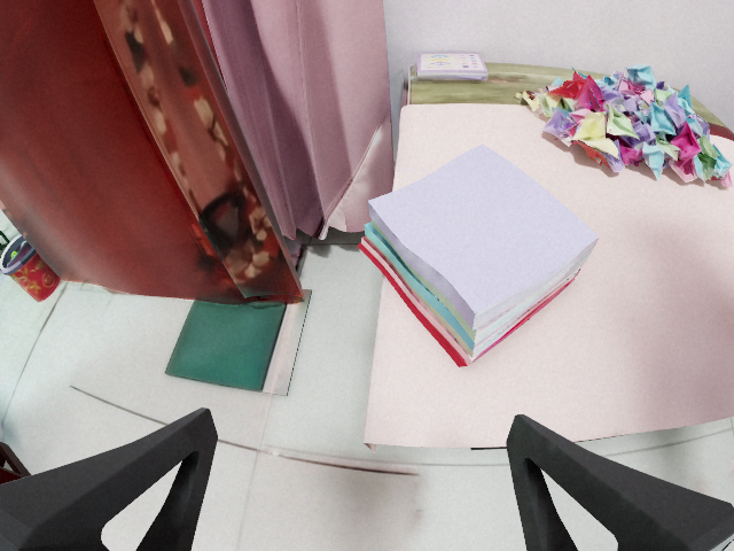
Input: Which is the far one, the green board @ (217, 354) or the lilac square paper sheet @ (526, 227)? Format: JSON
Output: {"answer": "green board"}
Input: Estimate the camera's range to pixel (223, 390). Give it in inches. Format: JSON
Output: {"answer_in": 31.8}
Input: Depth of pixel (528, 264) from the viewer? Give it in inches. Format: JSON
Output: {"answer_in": 8.9}
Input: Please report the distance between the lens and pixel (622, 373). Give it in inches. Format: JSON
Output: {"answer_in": 9.2}
